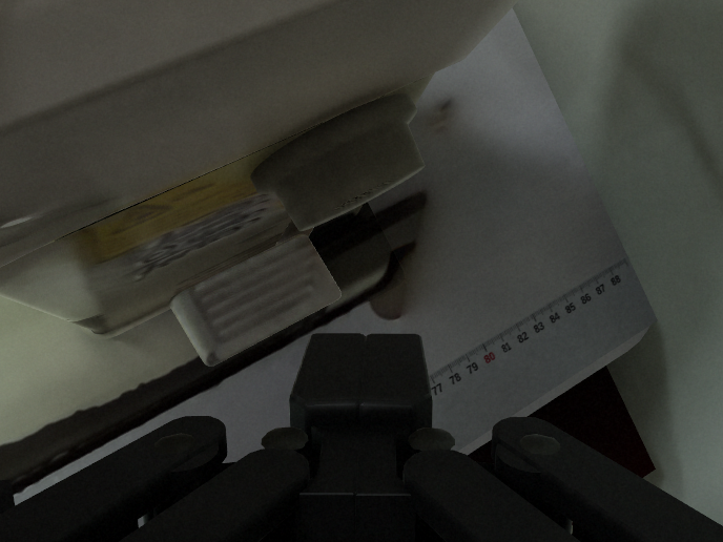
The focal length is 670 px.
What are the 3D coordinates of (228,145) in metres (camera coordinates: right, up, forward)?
(-0.028, 0.026, 0.140)

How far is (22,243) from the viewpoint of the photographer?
5.31 inches

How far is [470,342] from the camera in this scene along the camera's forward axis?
1.034ft

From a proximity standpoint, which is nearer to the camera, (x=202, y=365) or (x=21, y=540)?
(x=21, y=540)

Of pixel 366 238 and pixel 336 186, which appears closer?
pixel 336 186

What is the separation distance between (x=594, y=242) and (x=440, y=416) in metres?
0.12

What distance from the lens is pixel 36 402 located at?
0.27m

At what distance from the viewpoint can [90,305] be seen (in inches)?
8.65

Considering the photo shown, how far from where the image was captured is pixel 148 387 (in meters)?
0.28

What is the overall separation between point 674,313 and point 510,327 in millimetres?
83

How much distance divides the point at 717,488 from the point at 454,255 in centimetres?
19.5

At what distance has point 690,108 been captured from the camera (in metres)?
0.26

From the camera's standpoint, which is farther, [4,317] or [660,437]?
[660,437]

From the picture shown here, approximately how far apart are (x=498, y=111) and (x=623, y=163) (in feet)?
0.21

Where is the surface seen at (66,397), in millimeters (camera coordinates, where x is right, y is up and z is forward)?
(-118, -50, 274)

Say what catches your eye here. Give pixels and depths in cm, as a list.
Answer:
- stitch length dial [327, 164]: 16.0 cm
- reverse lever [270, 288]: 22.1 cm

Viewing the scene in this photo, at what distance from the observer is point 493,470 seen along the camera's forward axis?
67 millimetres

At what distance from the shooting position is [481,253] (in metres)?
0.32
